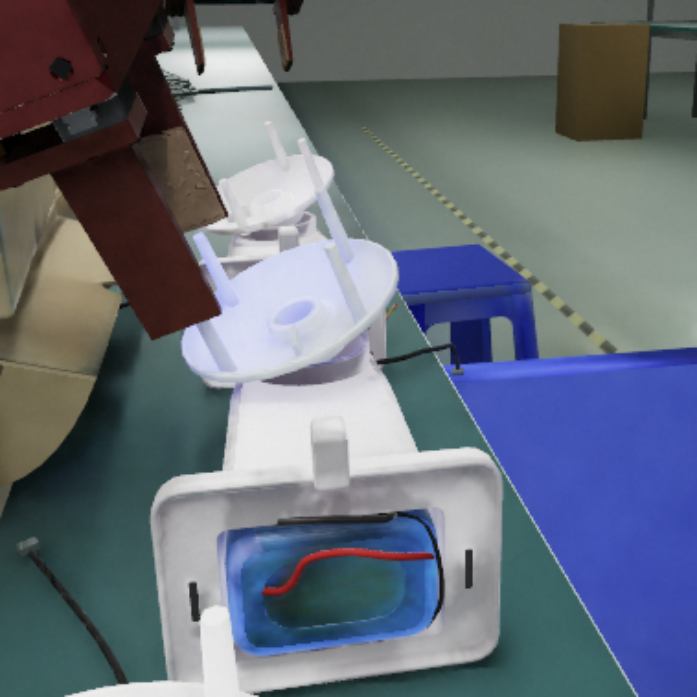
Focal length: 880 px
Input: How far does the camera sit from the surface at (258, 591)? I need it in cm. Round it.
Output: 24 cm from the camera.
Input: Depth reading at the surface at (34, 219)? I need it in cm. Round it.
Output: Around 40 cm.
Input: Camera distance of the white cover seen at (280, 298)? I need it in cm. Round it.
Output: It's about 35 cm away.
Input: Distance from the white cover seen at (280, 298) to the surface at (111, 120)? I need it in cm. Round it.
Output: The distance is about 14 cm.
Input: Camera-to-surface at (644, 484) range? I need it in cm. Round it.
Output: Looks like 62 cm.
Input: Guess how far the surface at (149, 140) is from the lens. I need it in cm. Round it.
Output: It's roughly 32 cm from the lens.
